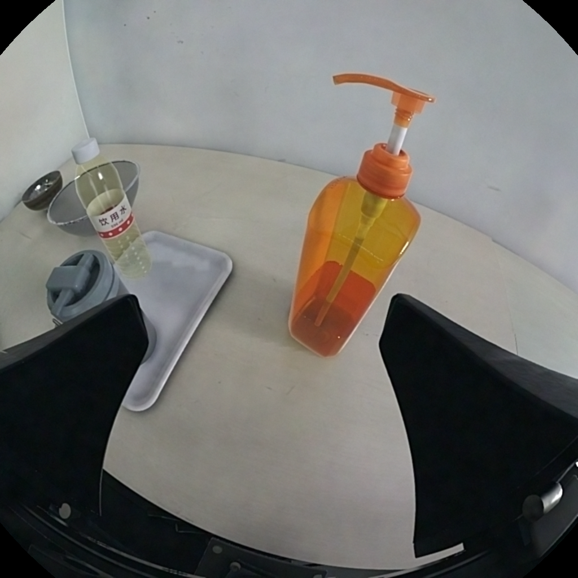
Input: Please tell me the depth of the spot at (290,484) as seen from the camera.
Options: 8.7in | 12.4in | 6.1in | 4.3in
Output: 8.7in
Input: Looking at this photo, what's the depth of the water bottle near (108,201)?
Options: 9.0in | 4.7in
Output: 9.0in
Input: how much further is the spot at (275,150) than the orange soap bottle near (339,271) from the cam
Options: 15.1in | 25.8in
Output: 15.1in
